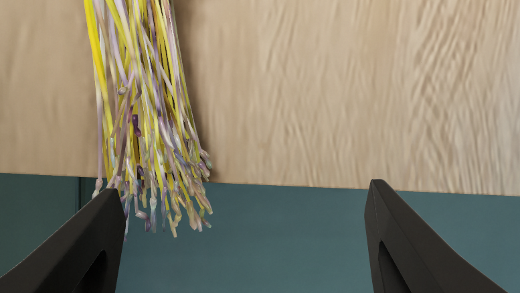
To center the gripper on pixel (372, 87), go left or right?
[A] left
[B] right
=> B
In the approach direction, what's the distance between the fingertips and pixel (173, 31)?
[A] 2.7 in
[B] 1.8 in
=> A
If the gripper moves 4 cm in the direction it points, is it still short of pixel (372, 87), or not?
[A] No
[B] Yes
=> B
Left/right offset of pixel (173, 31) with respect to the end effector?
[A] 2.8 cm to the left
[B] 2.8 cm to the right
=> A
